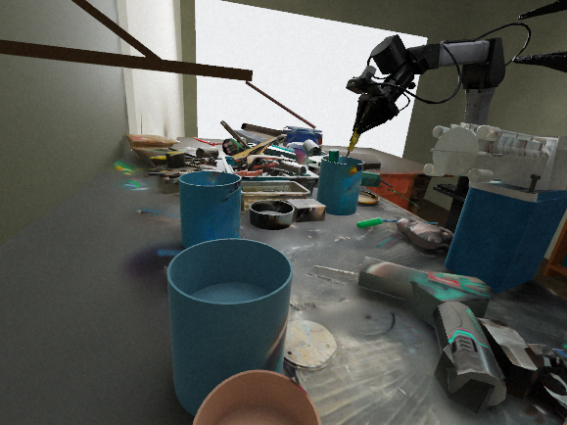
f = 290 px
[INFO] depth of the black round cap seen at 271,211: 69.8 centimeters
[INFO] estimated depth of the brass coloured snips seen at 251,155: 97.0 centimeters
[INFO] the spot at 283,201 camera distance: 71.1 centimeters
